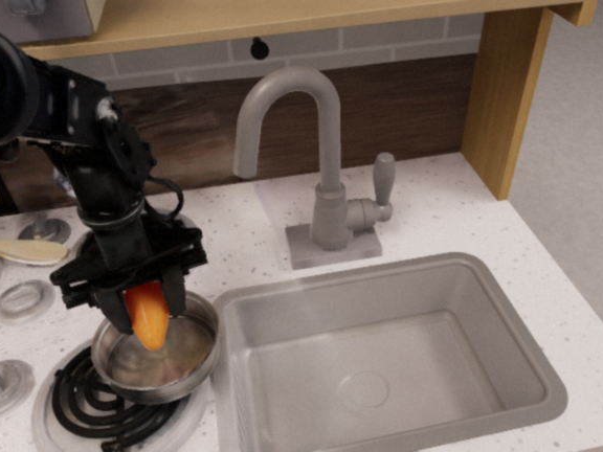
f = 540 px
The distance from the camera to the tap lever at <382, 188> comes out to 50.4 centimetres.
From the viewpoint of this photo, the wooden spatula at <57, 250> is 56.0 centimetres away.
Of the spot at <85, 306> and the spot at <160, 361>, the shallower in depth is the spot at <160, 361>.
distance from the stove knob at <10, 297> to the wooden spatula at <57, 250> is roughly 7.6 centimetres
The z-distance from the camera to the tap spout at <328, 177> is 48.5 centimetres.
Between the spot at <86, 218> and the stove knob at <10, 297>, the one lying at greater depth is the stove knob at <10, 297>.
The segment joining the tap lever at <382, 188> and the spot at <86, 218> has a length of 27.5 centimetres.
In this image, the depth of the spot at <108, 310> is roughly 36.5 centimetres.
